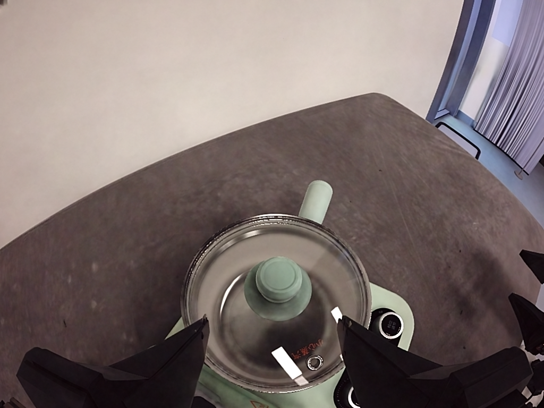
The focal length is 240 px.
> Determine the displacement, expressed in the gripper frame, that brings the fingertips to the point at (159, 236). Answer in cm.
left: 19.4, down: 2.3, forward: 27.3
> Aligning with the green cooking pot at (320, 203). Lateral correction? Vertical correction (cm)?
right: 5.4, up: 4.3
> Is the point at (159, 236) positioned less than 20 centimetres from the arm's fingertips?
No
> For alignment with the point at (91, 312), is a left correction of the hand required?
Yes
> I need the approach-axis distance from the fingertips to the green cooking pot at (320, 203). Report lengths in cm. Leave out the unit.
17.2
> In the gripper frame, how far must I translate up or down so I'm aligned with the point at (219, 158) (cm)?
up: 11.5
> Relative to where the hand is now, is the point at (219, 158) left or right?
left
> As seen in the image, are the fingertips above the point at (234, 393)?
Yes
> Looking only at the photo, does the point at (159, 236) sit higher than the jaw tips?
Yes
